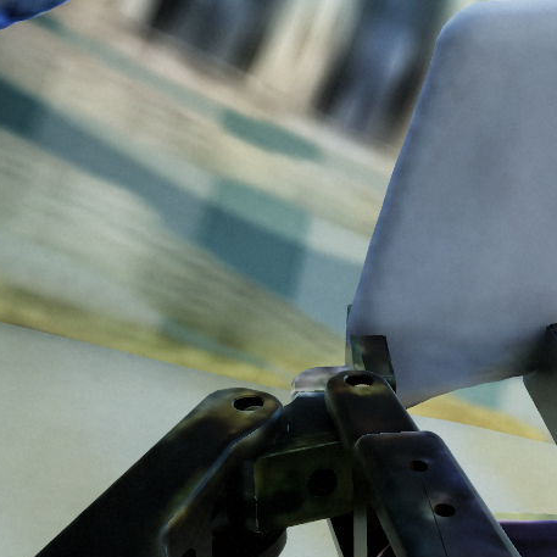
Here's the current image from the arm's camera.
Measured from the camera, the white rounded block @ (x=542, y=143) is 0.130m away.
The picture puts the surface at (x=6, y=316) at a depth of 0.217m.
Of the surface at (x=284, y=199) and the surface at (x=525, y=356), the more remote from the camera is the surface at (x=284, y=199).
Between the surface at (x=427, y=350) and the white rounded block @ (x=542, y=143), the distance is 0.049m.
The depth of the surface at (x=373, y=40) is 0.275m.
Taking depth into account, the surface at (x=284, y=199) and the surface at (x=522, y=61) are 0.146m apart.
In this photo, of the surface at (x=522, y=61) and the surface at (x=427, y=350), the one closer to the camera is the surface at (x=522, y=61).
